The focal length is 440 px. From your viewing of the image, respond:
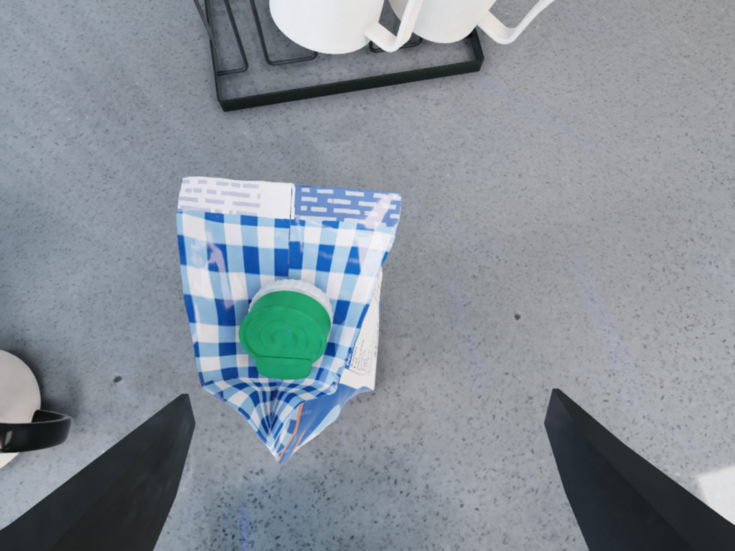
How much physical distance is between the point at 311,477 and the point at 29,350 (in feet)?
0.75

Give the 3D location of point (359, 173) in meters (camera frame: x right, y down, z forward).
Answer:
(-0.006, -0.084, 0.360)

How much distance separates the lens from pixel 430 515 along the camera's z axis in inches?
11.96

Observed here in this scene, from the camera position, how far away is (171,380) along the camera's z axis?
0.32 m

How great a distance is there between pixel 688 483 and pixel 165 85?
512 millimetres

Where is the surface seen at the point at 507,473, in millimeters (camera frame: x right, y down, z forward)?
(99, 141, 310)

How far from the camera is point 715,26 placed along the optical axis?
39.7 centimetres

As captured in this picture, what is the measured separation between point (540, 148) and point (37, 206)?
1.352 ft

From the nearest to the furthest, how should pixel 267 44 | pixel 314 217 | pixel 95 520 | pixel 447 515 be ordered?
pixel 95 520 < pixel 314 217 < pixel 447 515 < pixel 267 44

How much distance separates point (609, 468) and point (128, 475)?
8.7cm

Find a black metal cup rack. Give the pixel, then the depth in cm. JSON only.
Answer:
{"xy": [364, 83], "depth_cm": 36.9}

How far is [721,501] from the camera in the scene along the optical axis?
30.8 cm

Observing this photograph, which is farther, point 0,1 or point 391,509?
point 0,1

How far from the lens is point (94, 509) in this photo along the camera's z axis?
0.07 meters

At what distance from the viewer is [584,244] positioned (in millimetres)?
349

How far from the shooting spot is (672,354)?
33.1 centimetres

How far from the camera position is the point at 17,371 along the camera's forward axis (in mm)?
300

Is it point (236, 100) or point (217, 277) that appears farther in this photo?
point (236, 100)
